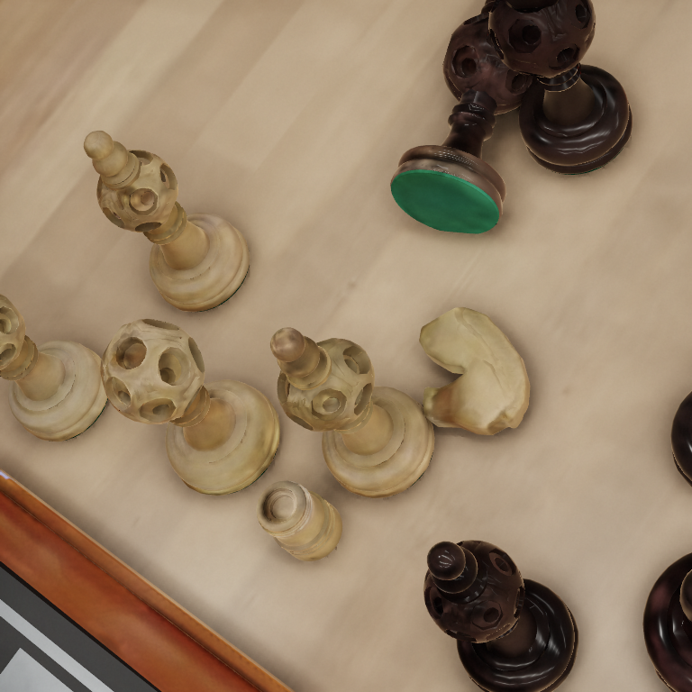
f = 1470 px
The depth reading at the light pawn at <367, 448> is 365 millimeters.
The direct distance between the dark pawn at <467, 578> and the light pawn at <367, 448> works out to 78 millimeters.
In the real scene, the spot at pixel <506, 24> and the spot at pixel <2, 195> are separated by 186 millimeters, point to point.
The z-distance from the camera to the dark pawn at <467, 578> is 293 millimeters.
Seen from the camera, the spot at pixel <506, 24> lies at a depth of 353 millimeters.
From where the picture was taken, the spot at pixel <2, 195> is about 464 millimeters away.
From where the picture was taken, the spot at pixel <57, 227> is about 451 millimeters away.
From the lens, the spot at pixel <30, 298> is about 442 millimeters away.
